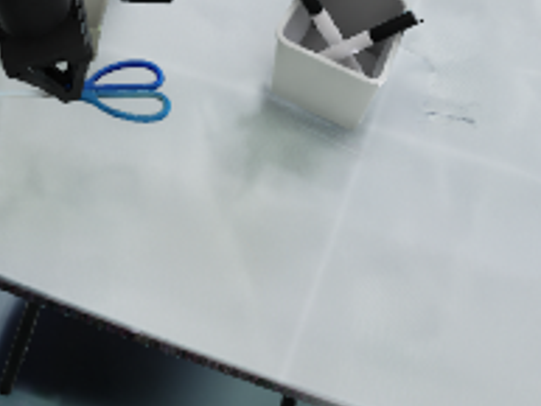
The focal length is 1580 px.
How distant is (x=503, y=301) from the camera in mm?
1321

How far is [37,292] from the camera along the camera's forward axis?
1.229 metres

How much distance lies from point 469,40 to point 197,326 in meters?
0.437

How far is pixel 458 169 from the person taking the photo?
140.5 centimetres

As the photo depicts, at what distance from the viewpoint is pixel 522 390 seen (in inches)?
49.87

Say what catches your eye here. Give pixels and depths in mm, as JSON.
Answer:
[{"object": "scissors", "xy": [93, 93], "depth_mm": 1278}]

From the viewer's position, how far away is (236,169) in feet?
4.441

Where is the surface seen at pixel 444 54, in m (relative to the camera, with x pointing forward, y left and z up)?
(1.494, -0.157, 0.135)

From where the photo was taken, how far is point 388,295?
4.265ft

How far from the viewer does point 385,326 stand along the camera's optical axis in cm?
127.9

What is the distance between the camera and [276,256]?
1302 millimetres

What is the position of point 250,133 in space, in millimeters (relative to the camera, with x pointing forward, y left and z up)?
(1384, 18, 61)
